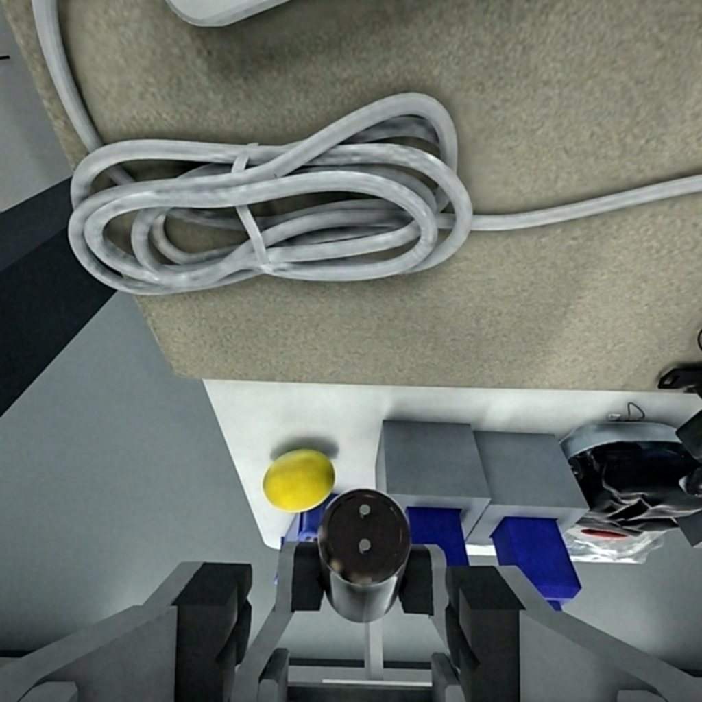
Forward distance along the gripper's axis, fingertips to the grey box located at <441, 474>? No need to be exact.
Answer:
About 25 centimeters.
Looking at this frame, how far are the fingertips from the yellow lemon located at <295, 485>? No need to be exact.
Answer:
30 centimeters.
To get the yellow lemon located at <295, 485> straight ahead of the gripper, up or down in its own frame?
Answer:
In the end effector's frame, pointing straight at the yellow lemon located at <295, 485> requires the gripper to move down.
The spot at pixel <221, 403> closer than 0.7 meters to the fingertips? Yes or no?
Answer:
yes
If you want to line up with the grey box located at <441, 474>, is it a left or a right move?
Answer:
For the grey box located at <441, 474>, it's right.
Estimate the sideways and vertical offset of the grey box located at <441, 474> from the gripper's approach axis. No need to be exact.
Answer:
You'd move 8 centimeters to the right and 4 centimeters down.
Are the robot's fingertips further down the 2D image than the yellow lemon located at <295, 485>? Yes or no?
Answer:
Yes.
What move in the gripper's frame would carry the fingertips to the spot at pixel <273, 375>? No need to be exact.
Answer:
The TCP reaches the spot at pixel <273, 375> after a tool-frame translation of 6 centimeters to the left, 5 centimeters up and 19 centimeters forward.
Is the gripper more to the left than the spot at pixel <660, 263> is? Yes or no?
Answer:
yes
